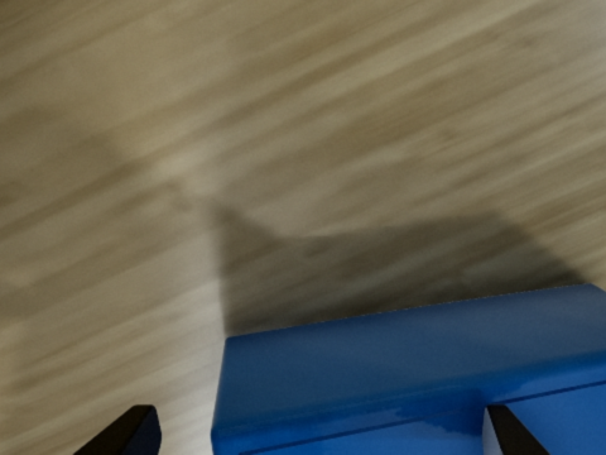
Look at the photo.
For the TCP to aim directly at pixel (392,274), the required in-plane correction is 16mm right and 13mm up.
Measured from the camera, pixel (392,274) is 150mm away.
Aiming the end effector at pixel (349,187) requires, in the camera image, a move up.
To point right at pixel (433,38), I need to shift 23mm right and 75mm up.
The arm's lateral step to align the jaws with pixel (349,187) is 5mm right.
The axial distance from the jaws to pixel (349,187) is 32mm.
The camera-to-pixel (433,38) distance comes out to 112mm.
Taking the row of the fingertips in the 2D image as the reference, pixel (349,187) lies above it.
